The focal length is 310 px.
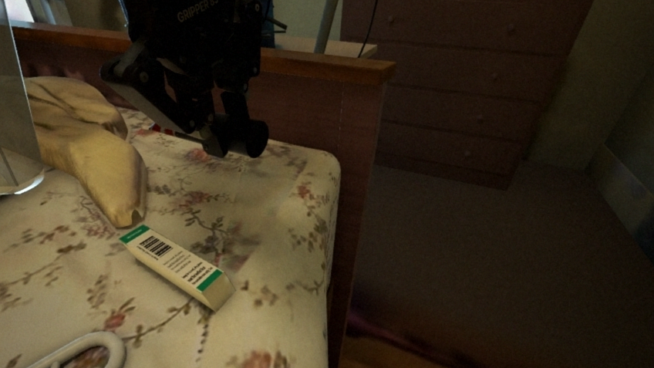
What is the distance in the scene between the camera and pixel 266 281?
276 millimetres

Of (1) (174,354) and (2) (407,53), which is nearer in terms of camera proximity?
(1) (174,354)

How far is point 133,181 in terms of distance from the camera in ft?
1.093

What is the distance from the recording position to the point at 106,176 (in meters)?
0.333

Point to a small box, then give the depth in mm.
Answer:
(165,261), 242 mm

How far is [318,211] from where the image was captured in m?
0.384

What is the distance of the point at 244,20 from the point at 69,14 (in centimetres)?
195.1

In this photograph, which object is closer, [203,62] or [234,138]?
[203,62]

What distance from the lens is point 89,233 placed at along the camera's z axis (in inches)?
11.79

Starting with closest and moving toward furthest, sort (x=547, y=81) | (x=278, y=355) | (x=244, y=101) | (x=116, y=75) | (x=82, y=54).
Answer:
1. (x=116, y=75)
2. (x=278, y=355)
3. (x=244, y=101)
4. (x=82, y=54)
5. (x=547, y=81)

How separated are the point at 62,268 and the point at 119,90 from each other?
193mm

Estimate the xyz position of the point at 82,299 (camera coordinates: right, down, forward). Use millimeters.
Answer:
(-200, 94, 243)

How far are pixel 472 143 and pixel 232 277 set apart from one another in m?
1.644

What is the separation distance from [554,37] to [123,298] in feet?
5.579

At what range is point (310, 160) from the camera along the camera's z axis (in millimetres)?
459

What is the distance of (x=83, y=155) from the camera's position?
35.2 centimetres

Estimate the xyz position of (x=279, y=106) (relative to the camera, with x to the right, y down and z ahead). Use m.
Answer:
(-0.079, -0.125, 0.497)

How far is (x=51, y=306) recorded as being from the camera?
0.236m

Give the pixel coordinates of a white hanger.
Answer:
(109,342)
